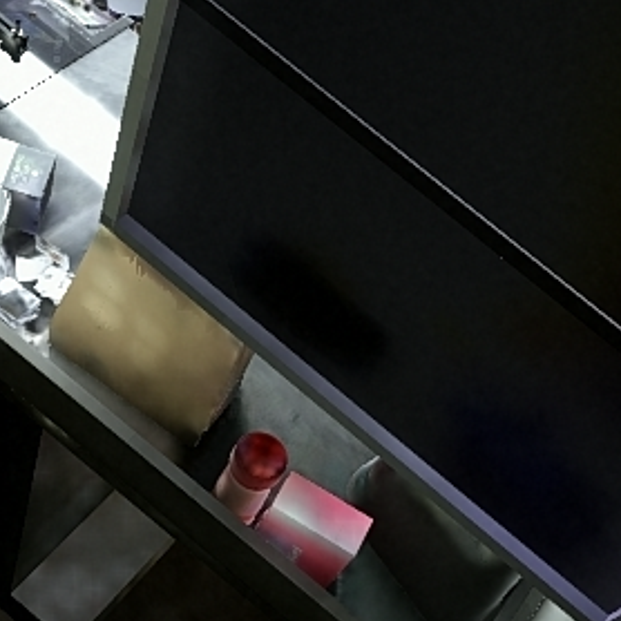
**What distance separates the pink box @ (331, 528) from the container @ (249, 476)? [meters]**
0.12 m

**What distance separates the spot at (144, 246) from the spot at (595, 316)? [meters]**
0.48 m

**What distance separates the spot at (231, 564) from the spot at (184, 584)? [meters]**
0.94 m

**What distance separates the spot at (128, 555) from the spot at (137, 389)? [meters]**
0.80 m

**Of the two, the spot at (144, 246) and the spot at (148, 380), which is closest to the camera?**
the spot at (144, 246)

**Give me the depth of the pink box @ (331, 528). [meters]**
1.34 m

